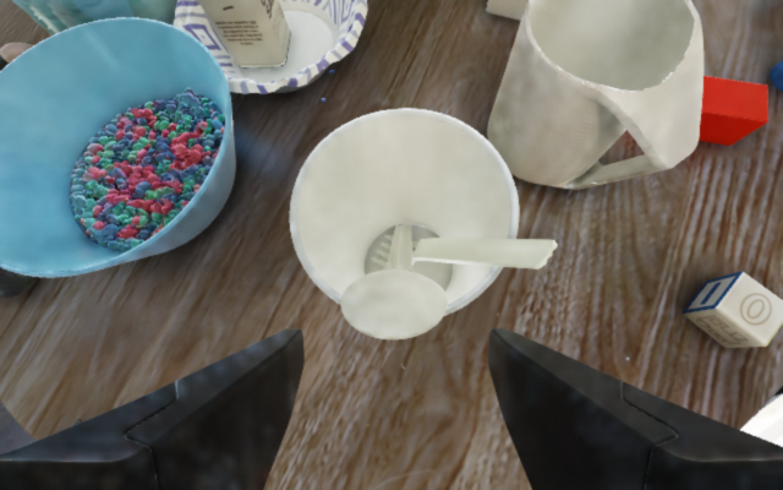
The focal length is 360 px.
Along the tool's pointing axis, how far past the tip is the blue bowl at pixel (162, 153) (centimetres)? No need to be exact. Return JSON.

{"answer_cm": 18}

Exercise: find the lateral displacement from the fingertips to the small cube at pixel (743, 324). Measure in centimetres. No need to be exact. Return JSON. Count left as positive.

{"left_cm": -19}

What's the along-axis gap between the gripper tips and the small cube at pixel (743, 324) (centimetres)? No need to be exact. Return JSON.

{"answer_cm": 10}

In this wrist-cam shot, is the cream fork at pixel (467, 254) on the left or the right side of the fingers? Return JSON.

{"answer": "right"}

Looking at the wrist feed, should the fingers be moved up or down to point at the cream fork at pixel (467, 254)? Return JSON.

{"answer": "up"}

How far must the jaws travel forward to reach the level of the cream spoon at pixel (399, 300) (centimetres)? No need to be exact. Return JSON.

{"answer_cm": 2}

